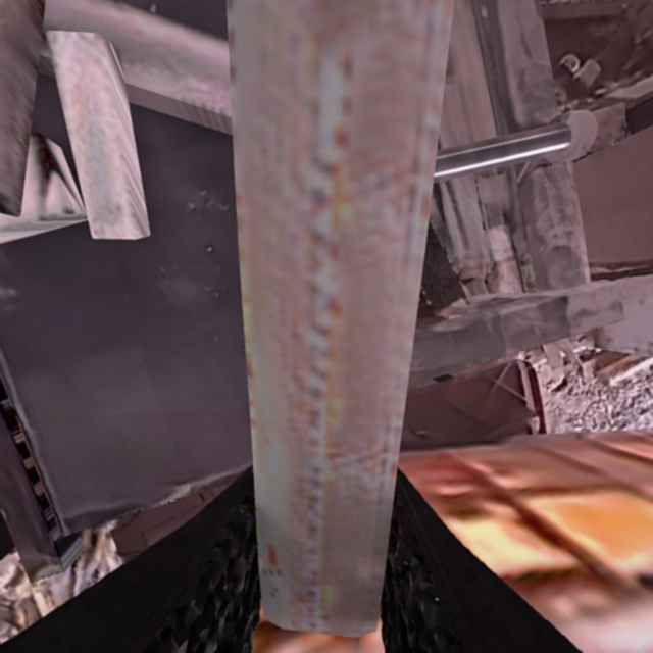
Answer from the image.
real distance the wooden offcut at (101, 128) to the point at (466, 337) (cm):
34.4
straight-line distance the point at (235, 262) to the point at (56, 408) (cm):
17.6
3D distance between the point at (72, 336) and the point at (136, 10) (cm):
22.5
the point at (136, 10) z-depth (cm):
21.3
measured depth of the wooden offcut at (101, 128) (cm):
20.3
